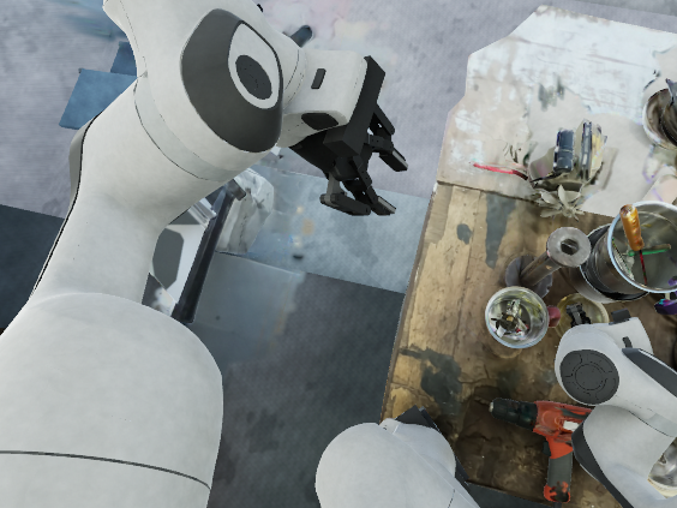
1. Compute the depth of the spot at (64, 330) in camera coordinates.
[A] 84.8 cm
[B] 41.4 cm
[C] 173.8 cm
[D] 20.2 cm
[D] 20.2 cm
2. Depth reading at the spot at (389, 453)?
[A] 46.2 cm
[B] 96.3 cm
[A] 46.2 cm
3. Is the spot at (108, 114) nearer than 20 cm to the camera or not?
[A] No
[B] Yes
[A] No
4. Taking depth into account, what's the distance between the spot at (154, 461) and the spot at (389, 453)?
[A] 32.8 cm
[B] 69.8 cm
[A] 32.8 cm
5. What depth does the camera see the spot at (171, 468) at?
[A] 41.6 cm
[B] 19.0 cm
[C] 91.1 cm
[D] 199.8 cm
[B] 19.0 cm
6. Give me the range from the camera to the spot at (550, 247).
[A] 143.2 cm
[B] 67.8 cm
[B] 67.8 cm
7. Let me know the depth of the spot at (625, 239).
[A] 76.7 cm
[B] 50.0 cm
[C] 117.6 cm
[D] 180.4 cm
[A] 76.7 cm
